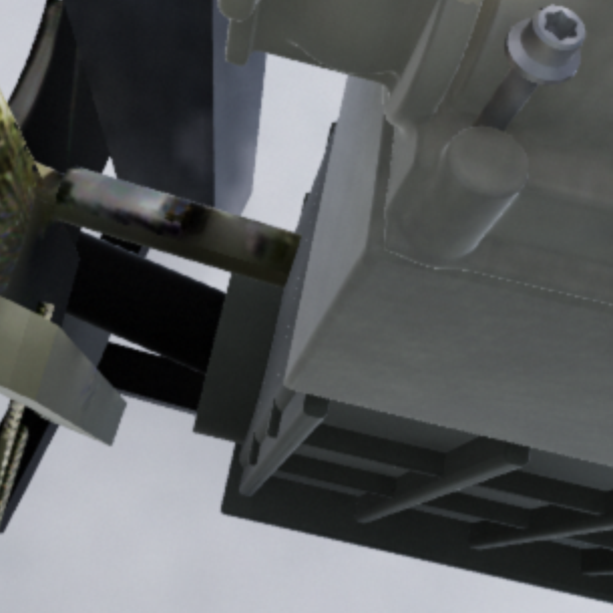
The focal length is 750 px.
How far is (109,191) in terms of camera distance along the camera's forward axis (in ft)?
0.987

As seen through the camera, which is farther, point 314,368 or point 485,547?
point 485,547

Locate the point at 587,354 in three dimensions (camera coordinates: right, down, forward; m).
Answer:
(0.073, 0.013, 0.202)

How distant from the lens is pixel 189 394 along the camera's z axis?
3.349 ft

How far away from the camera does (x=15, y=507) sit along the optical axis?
100.0 cm

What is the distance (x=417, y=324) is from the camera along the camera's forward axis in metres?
0.205

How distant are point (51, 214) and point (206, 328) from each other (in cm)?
18.8

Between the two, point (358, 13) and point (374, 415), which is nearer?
point (358, 13)

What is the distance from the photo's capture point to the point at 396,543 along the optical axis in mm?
517

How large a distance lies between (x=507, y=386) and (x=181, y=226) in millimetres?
142

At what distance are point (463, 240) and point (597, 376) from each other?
0.082 meters

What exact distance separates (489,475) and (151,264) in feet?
0.967

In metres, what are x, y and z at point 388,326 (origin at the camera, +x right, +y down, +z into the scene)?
(0.022, 0.006, 0.209)

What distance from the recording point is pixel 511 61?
0.429ft

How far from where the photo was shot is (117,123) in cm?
81.3

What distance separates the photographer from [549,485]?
1.215ft

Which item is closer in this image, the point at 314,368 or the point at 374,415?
the point at 314,368
